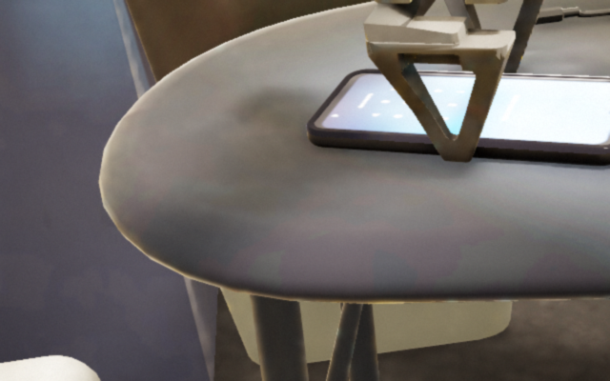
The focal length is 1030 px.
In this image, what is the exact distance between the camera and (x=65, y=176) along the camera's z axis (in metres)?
0.873

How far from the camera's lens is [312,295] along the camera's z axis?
47.5 cm

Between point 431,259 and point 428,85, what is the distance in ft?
0.500

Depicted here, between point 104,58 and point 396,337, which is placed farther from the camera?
point 396,337

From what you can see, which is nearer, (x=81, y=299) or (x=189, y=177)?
(x=189, y=177)

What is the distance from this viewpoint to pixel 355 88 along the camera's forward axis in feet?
1.956

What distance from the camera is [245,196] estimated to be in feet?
1.731

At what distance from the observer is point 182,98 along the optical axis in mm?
646

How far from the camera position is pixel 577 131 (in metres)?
0.513

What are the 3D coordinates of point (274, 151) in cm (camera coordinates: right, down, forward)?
(-1.6, -2.1, 56.5)

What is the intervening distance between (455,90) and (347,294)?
160mm

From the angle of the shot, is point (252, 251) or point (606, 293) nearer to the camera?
point (606, 293)

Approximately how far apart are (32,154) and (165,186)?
13.67 inches

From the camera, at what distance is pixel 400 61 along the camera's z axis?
48.7cm

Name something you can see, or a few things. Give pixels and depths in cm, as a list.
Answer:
- black cable (551, 14): 65.5 cm

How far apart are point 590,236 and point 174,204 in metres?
0.209

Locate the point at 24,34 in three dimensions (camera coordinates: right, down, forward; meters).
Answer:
(-0.220, -0.122, 0.809)

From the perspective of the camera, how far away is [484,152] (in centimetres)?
52.0
